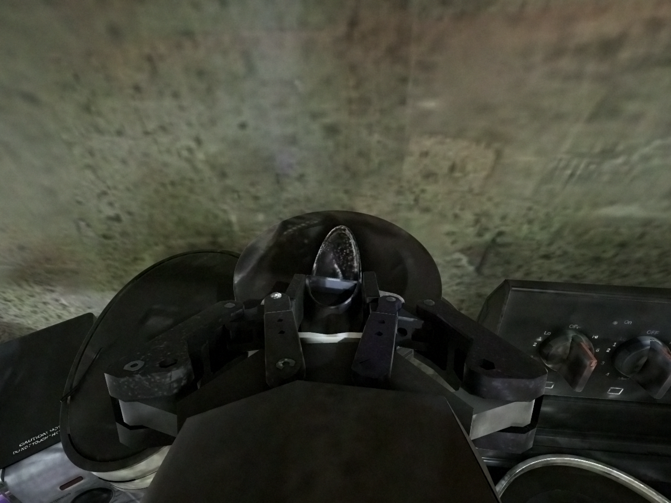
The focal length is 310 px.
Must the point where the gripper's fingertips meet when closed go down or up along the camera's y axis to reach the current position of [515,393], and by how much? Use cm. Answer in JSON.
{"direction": "down", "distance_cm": 1.9}

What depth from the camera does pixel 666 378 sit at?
286 mm

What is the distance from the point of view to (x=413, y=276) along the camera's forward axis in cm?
21.9

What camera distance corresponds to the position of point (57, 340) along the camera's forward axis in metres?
0.409

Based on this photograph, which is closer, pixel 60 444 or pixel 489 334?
pixel 489 334

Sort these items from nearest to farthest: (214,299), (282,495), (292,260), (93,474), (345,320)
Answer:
(282,495) < (345,320) < (292,260) < (214,299) < (93,474)

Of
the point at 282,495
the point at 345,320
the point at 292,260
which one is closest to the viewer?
the point at 282,495

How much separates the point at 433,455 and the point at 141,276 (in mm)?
370

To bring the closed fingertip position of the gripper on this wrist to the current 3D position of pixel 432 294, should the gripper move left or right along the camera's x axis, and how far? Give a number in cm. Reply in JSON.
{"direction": "right", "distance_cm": 6.6}

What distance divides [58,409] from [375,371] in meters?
0.428

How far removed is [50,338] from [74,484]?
0.609 ft

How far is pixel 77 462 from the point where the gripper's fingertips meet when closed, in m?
0.224

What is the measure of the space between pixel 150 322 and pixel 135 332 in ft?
0.048

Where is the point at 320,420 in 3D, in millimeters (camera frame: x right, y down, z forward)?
(-3, 28, 52)

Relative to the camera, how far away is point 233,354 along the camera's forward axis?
0.142 metres

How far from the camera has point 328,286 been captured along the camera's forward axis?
18.9 centimetres

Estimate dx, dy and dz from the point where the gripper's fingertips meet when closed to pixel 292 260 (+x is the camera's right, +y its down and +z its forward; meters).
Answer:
(-0.033, -0.016, 0.053)

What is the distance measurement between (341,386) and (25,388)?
0.484 m

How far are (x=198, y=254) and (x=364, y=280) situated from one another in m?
0.253

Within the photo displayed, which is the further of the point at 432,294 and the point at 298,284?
the point at 432,294

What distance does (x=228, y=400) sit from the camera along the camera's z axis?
0.088 meters

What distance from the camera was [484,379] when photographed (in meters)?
0.094

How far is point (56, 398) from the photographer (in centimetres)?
35.2

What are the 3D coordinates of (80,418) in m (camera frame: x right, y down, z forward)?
(-0.196, 0.128, 0.240)

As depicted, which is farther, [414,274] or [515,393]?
[414,274]

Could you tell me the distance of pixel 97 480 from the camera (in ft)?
1.105

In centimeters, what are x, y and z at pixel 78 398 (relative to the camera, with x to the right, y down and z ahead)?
(-20.6, 11.8, 25.1)
